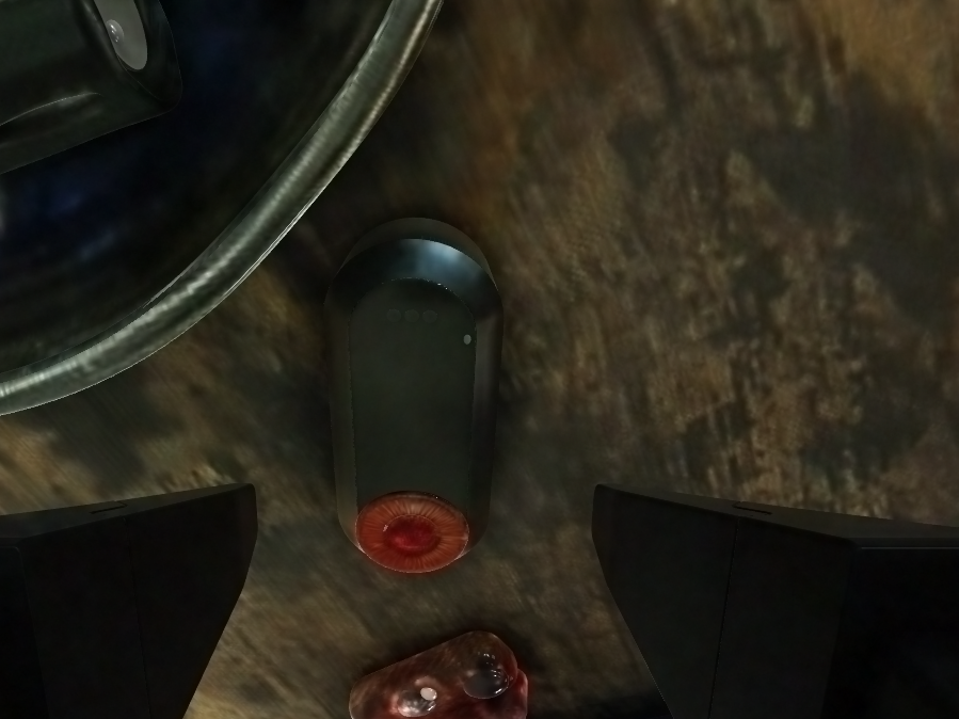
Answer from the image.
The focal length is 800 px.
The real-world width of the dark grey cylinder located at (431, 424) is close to 4cm.
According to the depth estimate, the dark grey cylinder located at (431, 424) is 18cm from the camera.
